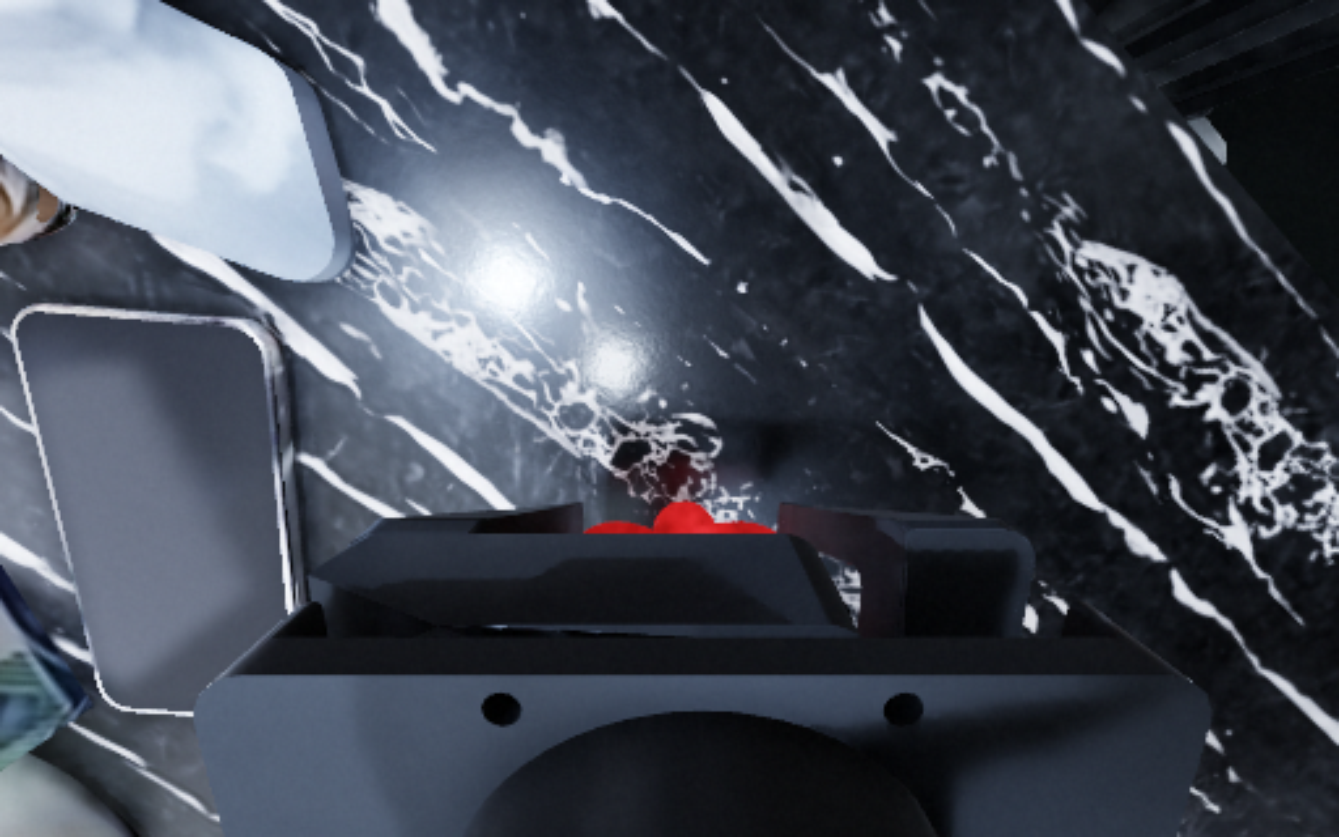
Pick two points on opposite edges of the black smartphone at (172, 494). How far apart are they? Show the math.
Actual size ≈ 7.9 cm
Endpoints: (58, 523), (295, 465)
Apparent size = √((295 − 58)² + (523 − 465)²) = 244 px
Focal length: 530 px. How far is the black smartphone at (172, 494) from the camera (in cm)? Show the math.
Distance from the camera = focal length × actual size ÷ apparent size = 530 × 7.9 ÷ 244 = 17.2 cm
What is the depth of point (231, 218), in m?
0.143
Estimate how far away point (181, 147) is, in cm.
13.9
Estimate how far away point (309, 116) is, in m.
0.145
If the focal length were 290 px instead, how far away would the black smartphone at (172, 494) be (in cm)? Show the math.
Distance from the camera = focal length × actual size ÷ apparent size = 290 × 7.9 ÷ 244 = 9.4 cm
